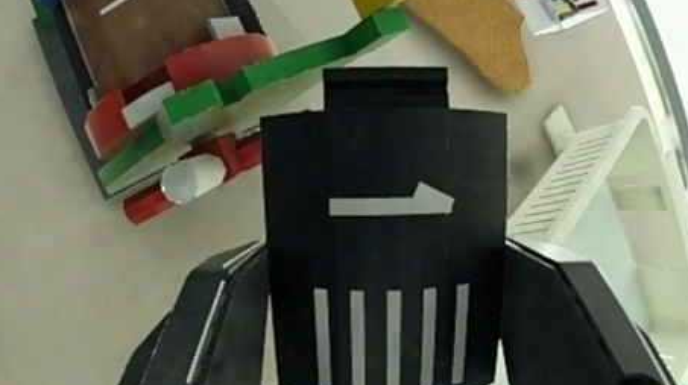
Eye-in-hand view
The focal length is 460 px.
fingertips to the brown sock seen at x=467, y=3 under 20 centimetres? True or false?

false

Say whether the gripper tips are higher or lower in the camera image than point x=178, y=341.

higher

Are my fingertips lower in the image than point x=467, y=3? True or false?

true

